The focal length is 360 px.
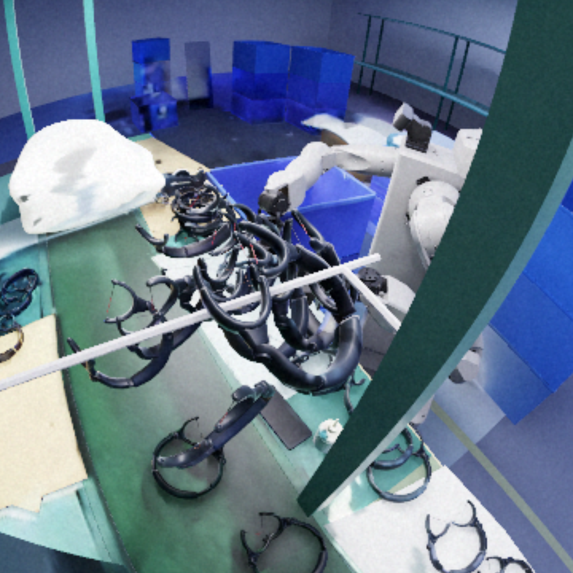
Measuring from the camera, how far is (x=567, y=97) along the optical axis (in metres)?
0.120

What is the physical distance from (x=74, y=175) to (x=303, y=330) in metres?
1.161

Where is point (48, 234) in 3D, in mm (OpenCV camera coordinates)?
(-1007, -240, 1287)

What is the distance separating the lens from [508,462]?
4.973 ft

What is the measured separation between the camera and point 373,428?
0.358 metres

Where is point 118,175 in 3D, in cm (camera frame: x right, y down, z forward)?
(-67.0, -46.0, 129.8)

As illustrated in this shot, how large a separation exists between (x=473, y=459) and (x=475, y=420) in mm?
234

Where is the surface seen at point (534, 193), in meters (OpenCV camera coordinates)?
(0.132, -0.051, 0.156)

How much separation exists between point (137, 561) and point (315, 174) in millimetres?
1158

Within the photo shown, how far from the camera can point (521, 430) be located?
1.662 meters

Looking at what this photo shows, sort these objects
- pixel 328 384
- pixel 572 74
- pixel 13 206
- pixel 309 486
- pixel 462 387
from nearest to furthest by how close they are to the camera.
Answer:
pixel 572 74
pixel 328 384
pixel 309 486
pixel 13 206
pixel 462 387

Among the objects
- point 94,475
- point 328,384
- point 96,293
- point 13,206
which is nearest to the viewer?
point 328,384

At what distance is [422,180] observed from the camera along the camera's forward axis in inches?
34.59

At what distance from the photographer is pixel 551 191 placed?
152mm

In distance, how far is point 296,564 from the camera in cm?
58.7

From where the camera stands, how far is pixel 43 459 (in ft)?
2.129

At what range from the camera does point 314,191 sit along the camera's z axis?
7.136 feet

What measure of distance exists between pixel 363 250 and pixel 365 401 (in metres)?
2.403

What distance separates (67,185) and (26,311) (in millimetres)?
500

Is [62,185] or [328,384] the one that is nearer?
[328,384]

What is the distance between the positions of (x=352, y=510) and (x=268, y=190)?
31.99 inches

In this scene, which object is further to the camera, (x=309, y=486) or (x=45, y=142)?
(x=45, y=142)
